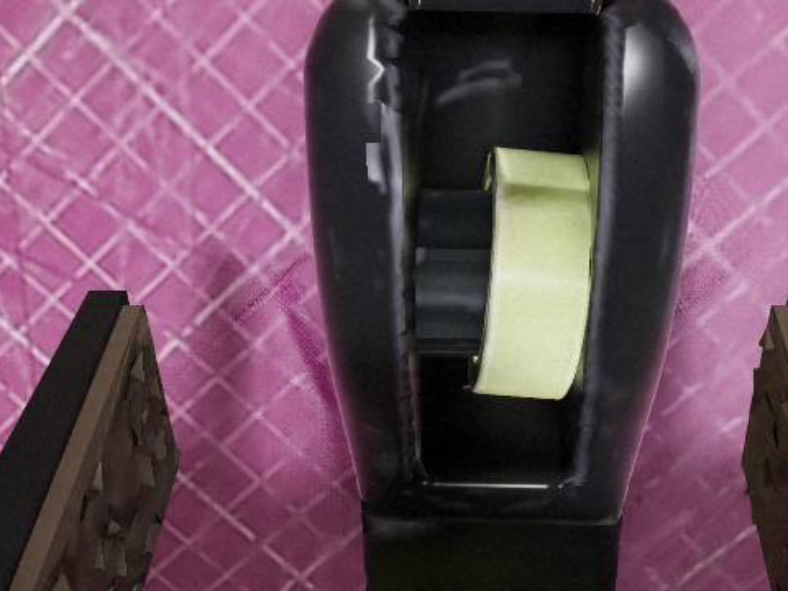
Robot, is point 448,160 under 8 cm from your finger tips? Format: JSON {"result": true}
Where along the depth axis is point 260,445, counting from the camera? Use cm. Format: JSON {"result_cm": 22.0}
Check the distance from my fingertips to point 250,480. Use cm. Format: JSON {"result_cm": 10.0}
Should you shift left or right to be lined up with point 260,445? Format: JSON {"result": "left"}
